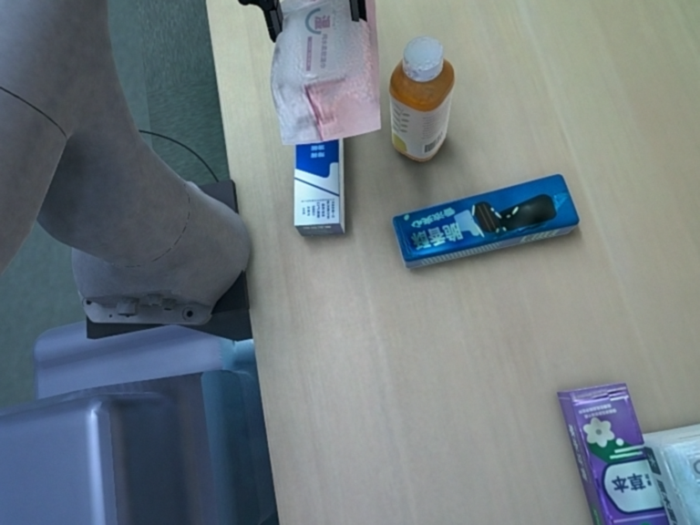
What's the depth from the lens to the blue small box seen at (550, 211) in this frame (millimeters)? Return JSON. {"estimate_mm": 544}
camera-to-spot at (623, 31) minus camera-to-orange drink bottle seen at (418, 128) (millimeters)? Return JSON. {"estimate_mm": 99}
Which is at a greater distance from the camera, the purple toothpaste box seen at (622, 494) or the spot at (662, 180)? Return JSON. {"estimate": "spot at (662, 180)"}
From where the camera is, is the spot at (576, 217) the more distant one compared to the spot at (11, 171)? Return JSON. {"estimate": true}
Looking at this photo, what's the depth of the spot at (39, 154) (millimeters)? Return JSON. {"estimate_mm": 288}
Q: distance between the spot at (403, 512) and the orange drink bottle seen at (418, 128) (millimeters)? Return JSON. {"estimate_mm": 416}
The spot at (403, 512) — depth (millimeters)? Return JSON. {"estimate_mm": 521}
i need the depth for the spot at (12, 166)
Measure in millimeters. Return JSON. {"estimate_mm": 272}
